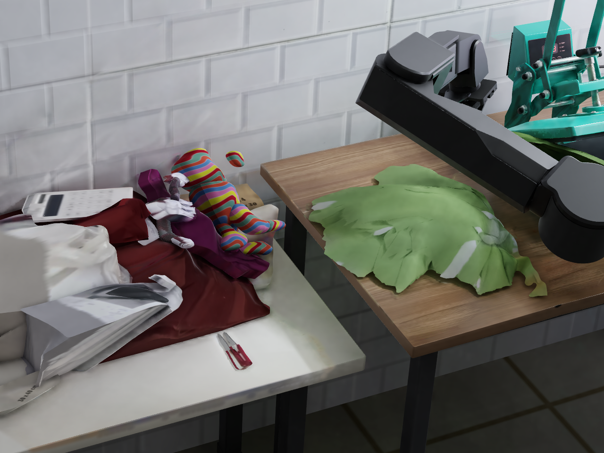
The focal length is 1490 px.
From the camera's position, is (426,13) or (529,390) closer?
(426,13)

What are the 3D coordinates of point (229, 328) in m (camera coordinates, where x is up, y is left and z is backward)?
(-0.184, 0.130, -2.676)

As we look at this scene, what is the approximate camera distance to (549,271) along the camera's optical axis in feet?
8.808

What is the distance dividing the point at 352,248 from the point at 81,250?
48.1 cm

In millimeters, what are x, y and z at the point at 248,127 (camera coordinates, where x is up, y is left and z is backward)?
(195, 104, -2929)

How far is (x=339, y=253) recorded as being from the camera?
8.768 feet

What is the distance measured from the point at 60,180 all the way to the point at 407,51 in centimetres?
76.6

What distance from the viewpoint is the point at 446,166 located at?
2962mm

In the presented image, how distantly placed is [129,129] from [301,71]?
363 millimetres

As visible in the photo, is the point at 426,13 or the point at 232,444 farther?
the point at 232,444

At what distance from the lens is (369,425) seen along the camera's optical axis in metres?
3.448

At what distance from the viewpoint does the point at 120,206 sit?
8.815 ft

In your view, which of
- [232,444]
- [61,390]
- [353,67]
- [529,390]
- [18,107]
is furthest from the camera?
[529,390]

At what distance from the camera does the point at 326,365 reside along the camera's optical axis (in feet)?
8.545

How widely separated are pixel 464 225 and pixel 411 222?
95 mm

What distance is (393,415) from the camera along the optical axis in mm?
3481

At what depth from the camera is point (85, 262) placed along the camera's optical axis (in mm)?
2558
